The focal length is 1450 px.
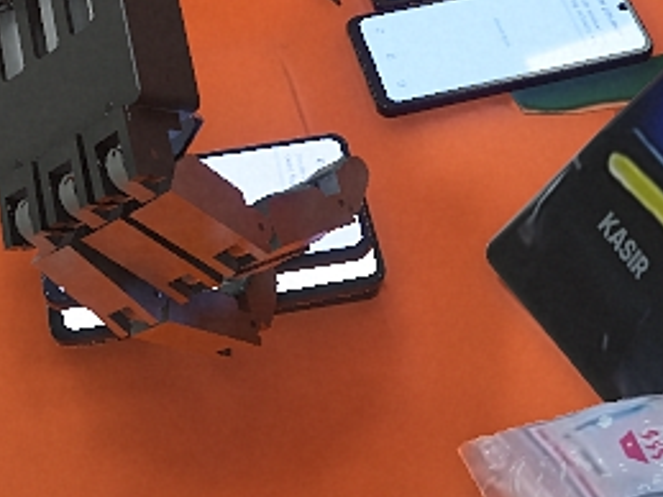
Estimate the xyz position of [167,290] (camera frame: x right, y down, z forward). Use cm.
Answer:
(-7.1, 1.8, 63.5)

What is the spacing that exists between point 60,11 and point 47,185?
0.243ft

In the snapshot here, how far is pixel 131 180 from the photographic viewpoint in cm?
56.9

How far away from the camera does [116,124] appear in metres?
0.57

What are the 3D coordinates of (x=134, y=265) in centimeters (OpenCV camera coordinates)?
(-8.4, 0.7, 62.2)

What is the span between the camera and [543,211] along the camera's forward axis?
721 mm

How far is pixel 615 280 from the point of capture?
696 mm

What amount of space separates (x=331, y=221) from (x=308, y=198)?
0.01 meters

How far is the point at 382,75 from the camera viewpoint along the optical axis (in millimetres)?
823

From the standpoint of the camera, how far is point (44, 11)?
0.62m

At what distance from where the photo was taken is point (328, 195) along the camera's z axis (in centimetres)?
65.0

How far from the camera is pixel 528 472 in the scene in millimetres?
653

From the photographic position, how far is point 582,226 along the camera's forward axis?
708mm

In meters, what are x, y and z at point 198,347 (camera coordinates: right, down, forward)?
(-0.062, 0.046, 0.677)
